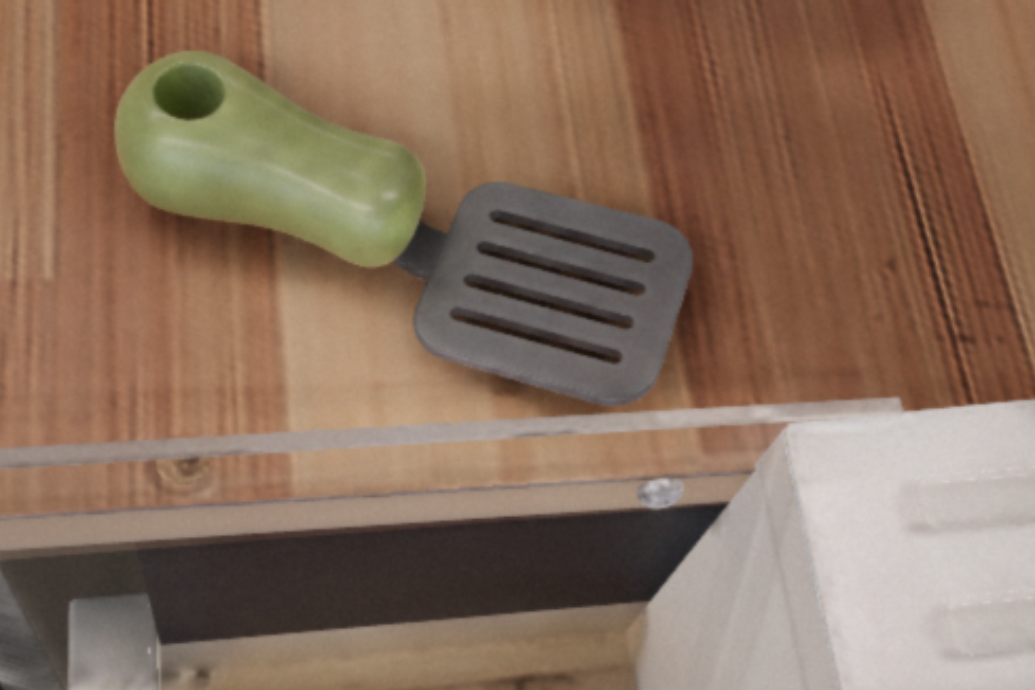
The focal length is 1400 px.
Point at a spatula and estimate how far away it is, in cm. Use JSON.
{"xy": [267, 166], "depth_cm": 19.5}
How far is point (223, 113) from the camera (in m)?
0.19
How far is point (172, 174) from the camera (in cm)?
19.4
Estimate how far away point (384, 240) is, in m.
0.20
